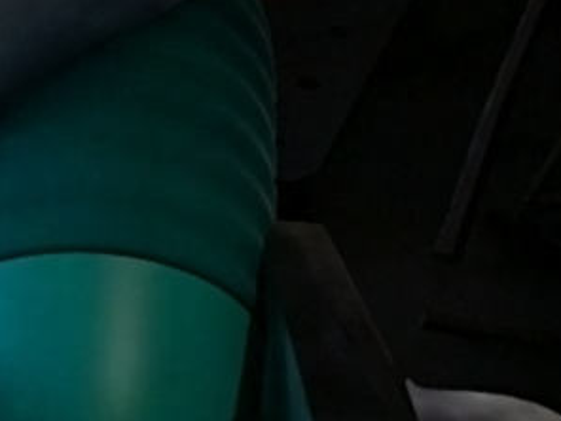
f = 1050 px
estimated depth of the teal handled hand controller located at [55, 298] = 7 cm
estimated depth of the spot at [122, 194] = 8 cm
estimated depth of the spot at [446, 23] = 32 cm
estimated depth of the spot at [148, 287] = 8 cm
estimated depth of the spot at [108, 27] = 9 cm
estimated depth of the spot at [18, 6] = 8 cm
